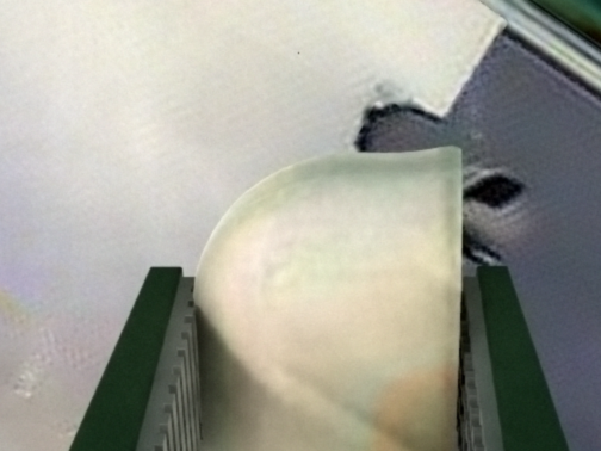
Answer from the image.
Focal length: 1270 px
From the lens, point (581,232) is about 335mm away.
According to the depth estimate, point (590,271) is 339mm from the camera.
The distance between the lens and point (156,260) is 343mm.
